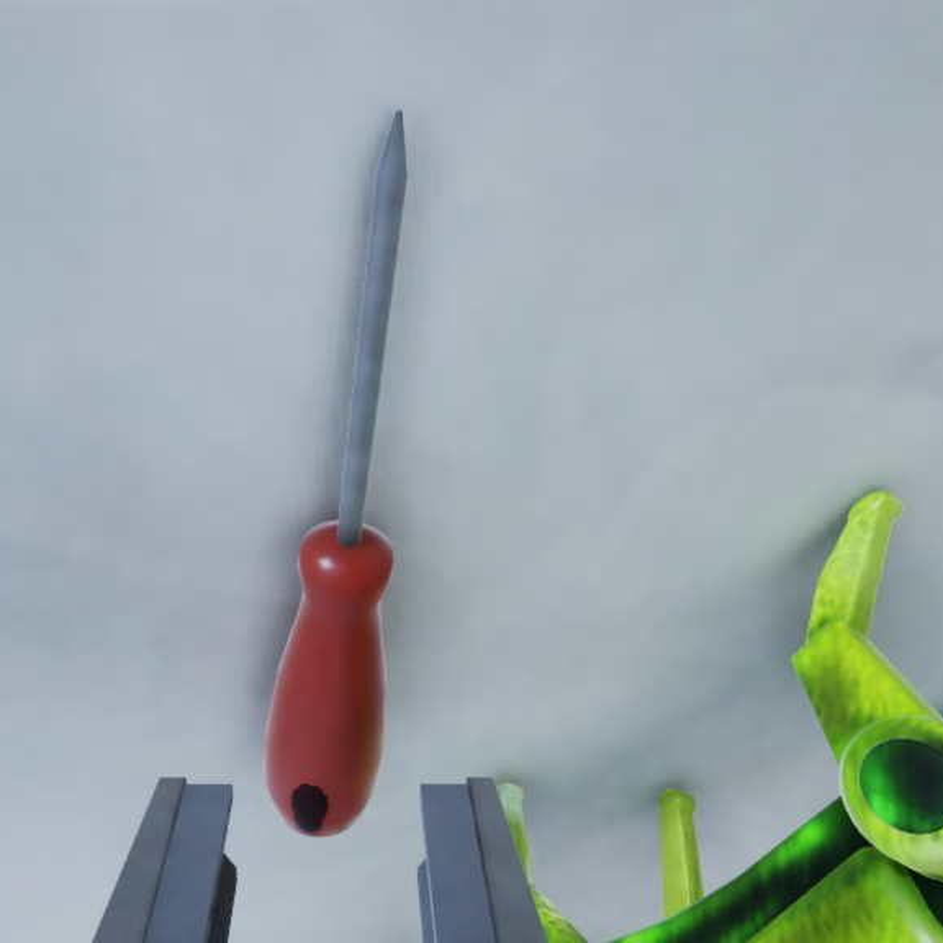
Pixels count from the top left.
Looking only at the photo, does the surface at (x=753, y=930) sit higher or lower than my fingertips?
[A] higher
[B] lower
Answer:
[B]
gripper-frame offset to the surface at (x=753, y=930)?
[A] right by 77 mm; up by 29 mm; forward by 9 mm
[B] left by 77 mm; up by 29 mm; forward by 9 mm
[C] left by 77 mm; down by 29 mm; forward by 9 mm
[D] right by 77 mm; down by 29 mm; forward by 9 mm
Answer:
[D]
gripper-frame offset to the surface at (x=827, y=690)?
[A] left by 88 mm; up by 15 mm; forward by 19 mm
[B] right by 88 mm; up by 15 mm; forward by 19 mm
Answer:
[B]
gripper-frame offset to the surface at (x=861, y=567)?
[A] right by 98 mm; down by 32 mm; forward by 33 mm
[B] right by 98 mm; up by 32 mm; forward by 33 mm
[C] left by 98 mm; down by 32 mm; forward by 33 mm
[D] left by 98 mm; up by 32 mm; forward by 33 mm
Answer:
[B]
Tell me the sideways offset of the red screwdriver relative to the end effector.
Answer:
Right by 2 mm
